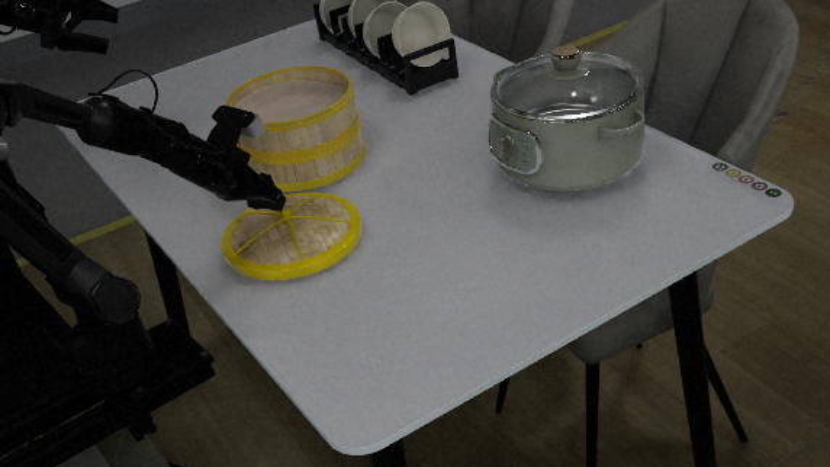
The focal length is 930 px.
Q1. How far off is the black bowl rack at [399, 70] from whoever took this picture?
[A] 117 cm
[B] 178 cm
A1. [B] 178 cm

Q2. How far is the cookware at [595, 76] from where the picture was taken?
[A] 139 cm
[B] 304 cm
A2. [A] 139 cm

Q3. Please tell me how long the cookware at [595, 76] is.
[A] 41 cm
[B] 74 cm
[C] 23 cm
A3. [C] 23 cm

